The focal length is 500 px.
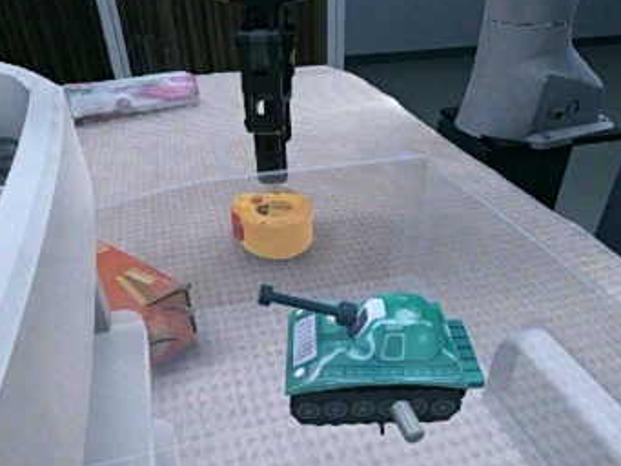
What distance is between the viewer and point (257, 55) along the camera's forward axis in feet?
1.049

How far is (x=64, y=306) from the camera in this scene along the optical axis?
0.255 ft

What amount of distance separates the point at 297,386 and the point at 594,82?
72.7 cm

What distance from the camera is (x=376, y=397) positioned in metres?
0.128

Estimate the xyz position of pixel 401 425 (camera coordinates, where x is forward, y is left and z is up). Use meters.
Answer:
(0.120, -0.023, -0.049)

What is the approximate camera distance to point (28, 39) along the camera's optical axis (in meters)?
1.100

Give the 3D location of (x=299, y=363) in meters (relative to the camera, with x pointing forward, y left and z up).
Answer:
(0.133, 0.003, -0.036)

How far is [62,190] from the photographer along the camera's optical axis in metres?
0.095

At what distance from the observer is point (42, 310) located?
0.217 feet

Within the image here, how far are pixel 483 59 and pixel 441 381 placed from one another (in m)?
0.653

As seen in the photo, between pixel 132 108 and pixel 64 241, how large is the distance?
0.772m

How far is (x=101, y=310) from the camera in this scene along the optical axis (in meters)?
0.168

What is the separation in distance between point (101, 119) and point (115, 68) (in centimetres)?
70.2

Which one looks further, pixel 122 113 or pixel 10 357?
pixel 122 113

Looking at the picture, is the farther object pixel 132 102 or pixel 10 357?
pixel 132 102

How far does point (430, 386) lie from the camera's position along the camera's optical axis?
12.8 cm

